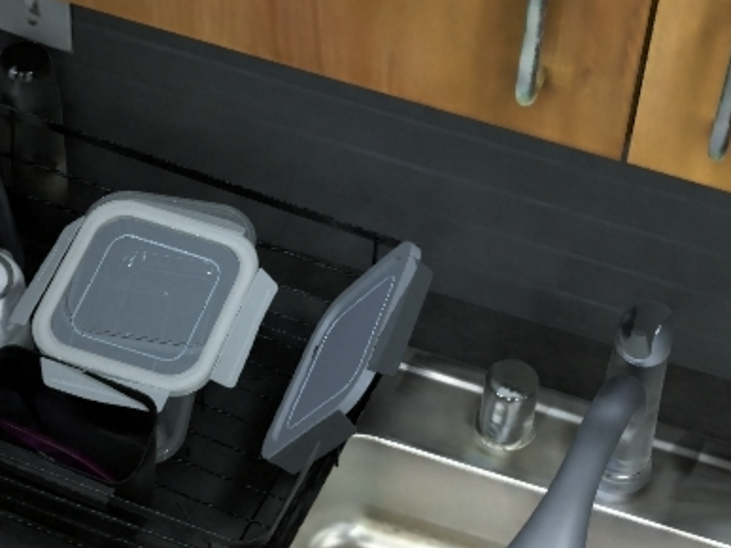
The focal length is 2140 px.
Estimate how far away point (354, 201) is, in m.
1.743
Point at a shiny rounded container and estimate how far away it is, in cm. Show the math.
Position in the image: (36, 82)
Edges: (29, 41), (29, 112)
Apparent size = 112 - 41 = 71 px
Physical size ~ 5.6 cm
Distance = focal length * physical size / apparent size = 2140 * 5.6 / 71 = 168.8 cm
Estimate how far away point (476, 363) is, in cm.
175.0
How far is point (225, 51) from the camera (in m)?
1.662
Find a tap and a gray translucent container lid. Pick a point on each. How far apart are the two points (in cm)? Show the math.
Tap: pixel (637, 342), depth ~ 145.2 cm
Gray translucent container lid: pixel (329, 386), depth ~ 155.0 cm
Gap in the image plane ~ 22.1 cm
Depth gap = 155.0 - 145.2 = 9.8 cm
Straight-line distance = sqrt(gap in the image plane**2 + depth gap**2) = sqrt(22.1**2 + 9.8**2) = 24.2 cm
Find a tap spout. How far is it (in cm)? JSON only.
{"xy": [550, 537], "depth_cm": 140.2}
